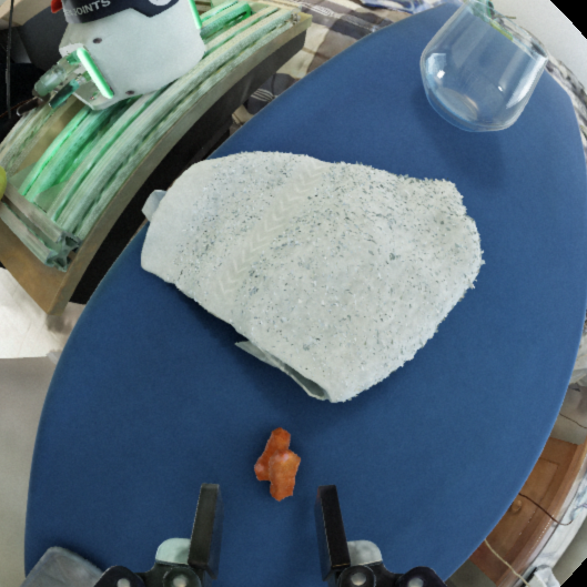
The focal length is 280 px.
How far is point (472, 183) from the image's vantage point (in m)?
0.172

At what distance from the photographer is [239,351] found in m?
0.136

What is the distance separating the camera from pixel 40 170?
19.6cm

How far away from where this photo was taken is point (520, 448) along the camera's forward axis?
139mm

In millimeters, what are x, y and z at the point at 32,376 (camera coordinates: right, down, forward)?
(-889, 286, 635)

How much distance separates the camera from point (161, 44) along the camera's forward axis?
0.178 metres

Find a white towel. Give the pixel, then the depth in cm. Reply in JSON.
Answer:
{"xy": [345, 245], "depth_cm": 9.8}

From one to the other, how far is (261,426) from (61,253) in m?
0.242

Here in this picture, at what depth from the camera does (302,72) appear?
0.505m

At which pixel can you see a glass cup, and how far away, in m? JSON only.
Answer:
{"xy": [487, 88], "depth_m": 0.123}

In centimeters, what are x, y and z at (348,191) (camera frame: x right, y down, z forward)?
(2.3, -4.2, 10.8)

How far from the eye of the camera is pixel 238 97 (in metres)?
0.345

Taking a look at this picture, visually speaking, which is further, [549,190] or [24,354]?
[24,354]

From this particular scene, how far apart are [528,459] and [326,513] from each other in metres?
0.190

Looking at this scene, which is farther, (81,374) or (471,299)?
(471,299)

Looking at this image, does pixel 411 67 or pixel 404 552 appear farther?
pixel 411 67

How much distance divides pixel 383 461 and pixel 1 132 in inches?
24.42

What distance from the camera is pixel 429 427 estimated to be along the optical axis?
0.447 ft

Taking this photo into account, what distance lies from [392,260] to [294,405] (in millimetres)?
85
